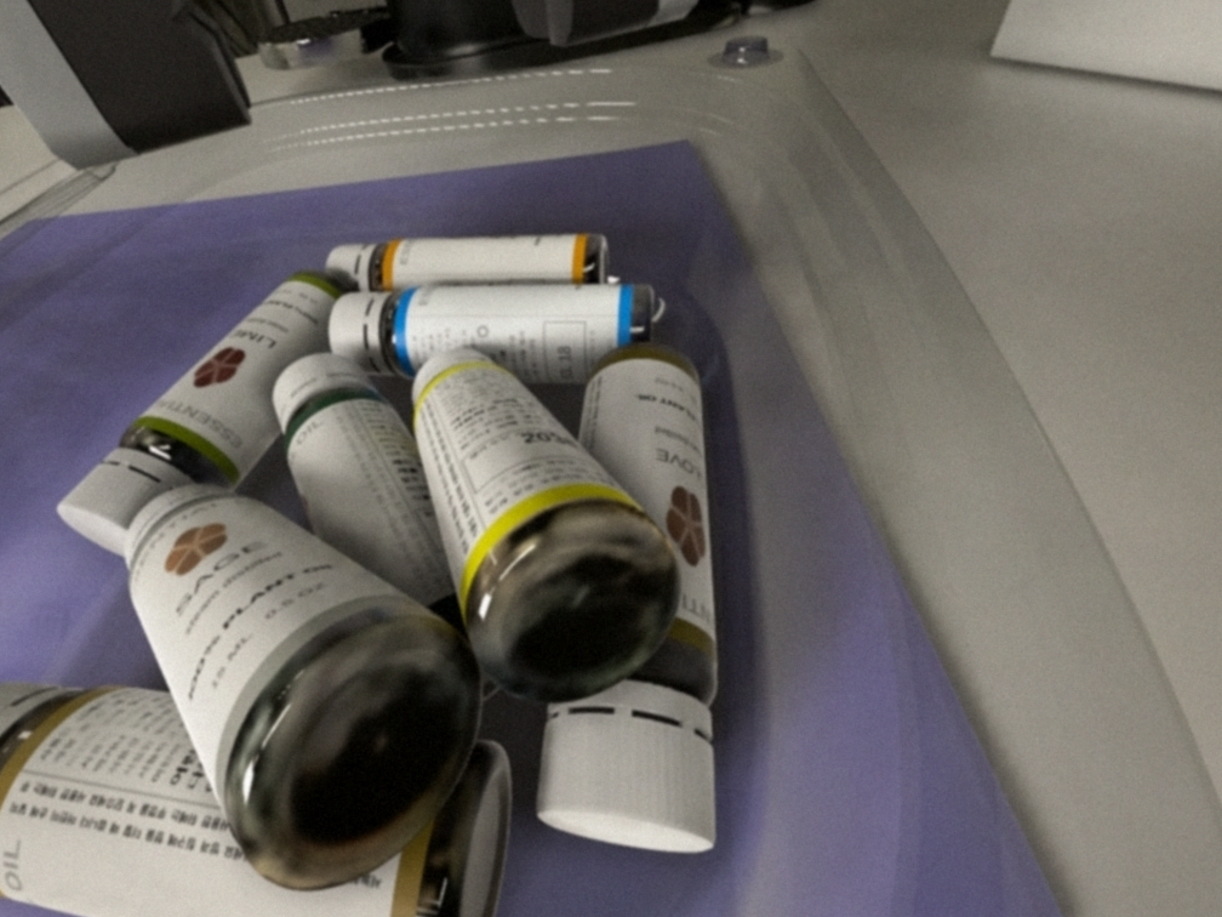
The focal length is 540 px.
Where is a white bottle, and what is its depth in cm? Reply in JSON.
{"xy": [604, 610], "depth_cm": 5.7}
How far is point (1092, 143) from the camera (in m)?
0.204
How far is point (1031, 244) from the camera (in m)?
0.164
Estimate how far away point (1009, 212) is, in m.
0.178
